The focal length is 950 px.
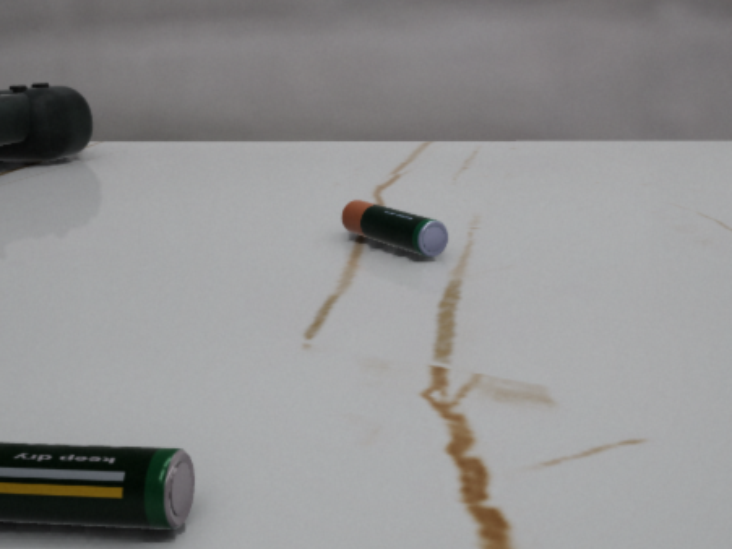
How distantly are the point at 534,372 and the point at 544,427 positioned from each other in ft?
0.08

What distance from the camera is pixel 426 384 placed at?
17.2cm

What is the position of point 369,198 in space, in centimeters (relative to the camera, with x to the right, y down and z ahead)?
(0.1, -2.8, 35.6)

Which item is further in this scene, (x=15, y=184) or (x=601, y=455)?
(x=15, y=184)

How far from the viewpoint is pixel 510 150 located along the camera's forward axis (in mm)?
470

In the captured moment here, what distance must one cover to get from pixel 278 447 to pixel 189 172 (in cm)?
31.0

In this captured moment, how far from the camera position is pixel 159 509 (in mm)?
120

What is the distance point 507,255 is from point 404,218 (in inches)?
1.19

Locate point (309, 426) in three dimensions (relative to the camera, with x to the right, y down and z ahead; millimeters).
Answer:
(-9, 25, 156)

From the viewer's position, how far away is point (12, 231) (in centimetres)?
32.5

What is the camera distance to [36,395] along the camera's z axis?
17.5 centimetres

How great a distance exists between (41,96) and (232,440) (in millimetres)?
380

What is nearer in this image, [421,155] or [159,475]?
[159,475]

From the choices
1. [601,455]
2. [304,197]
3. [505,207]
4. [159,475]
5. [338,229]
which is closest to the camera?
[159,475]

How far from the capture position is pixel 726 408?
0.15 meters

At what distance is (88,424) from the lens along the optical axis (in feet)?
0.53

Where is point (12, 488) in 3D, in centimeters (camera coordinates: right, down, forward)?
(-4.6, 2.8, 12.3)

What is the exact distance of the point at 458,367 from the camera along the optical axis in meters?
0.18

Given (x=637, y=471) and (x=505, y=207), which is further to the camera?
(x=505, y=207)

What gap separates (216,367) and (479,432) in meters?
0.06

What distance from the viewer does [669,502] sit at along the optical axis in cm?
12.6

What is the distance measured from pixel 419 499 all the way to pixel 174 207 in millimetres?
246

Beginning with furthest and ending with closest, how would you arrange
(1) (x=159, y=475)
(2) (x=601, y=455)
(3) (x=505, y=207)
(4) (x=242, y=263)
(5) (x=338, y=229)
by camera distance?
(3) (x=505, y=207)
(5) (x=338, y=229)
(4) (x=242, y=263)
(2) (x=601, y=455)
(1) (x=159, y=475)
